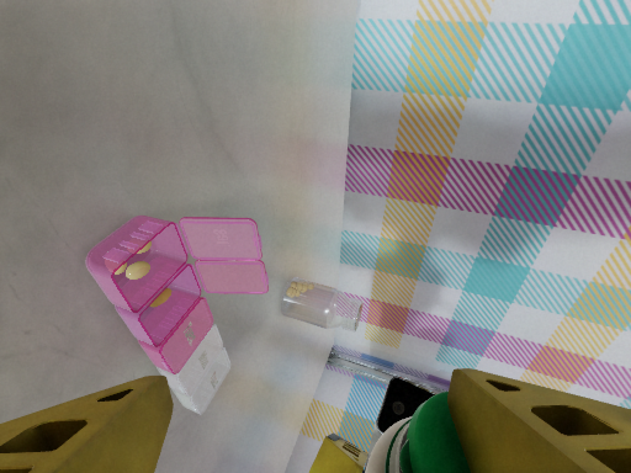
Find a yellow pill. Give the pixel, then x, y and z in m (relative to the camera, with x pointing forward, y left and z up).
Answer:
[139,270], at (0.155, 0.086, -0.017)

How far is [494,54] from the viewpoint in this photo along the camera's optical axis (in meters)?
0.403

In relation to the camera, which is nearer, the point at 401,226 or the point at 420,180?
the point at 420,180

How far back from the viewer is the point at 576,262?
20.24 inches

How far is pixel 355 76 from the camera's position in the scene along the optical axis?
47.3cm

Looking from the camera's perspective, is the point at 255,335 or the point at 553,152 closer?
the point at 255,335

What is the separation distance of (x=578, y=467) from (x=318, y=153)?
1.245ft

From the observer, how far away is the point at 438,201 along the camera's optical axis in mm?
537

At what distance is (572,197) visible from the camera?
1.520 ft

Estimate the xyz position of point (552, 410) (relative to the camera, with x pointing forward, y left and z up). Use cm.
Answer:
(6.5, -4.9, -3.6)

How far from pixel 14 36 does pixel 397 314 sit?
72.3 cm

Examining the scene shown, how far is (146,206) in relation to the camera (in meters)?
0.163

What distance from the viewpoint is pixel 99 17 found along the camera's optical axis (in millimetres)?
122

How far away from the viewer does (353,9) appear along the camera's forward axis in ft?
1.321

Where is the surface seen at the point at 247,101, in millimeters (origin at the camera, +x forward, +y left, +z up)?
(227, 49, 97)

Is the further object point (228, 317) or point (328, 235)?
point (328, 235)

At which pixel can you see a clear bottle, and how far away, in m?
(301,297), 0.376 m

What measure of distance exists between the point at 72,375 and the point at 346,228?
1.721ft

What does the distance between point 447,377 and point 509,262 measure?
379mm
